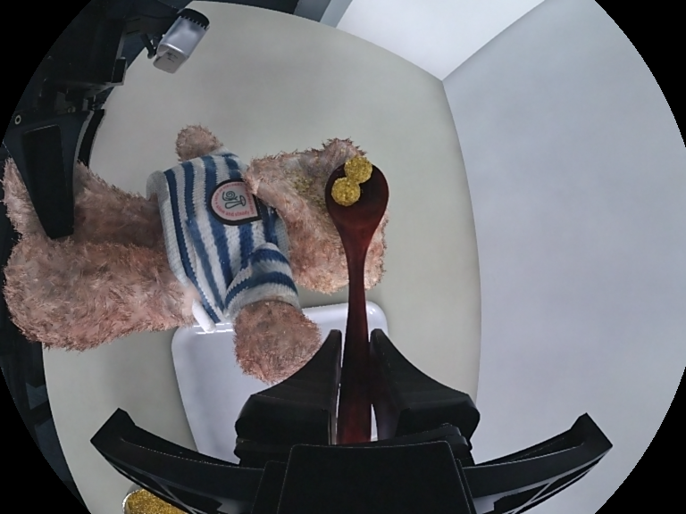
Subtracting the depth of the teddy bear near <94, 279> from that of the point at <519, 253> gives twenty-eight centimetres.
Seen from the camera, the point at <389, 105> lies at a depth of forty-two centimetres.
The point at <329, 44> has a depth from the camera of thirty-nine centimetres.
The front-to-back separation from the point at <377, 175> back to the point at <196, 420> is three centimetres.
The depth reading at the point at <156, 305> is eleven centimetres.
